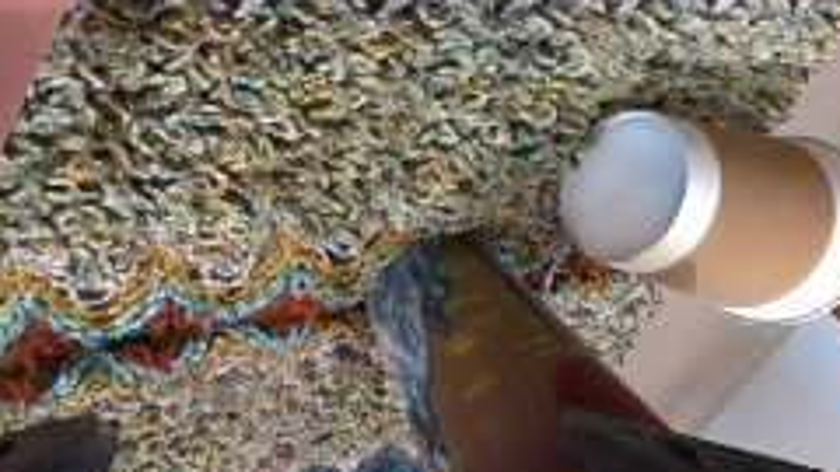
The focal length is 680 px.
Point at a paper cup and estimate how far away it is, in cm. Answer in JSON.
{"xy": [680, 183], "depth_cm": 21.4}
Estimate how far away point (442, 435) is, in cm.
20.8
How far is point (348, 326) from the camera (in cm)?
26.7
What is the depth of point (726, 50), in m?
0.244
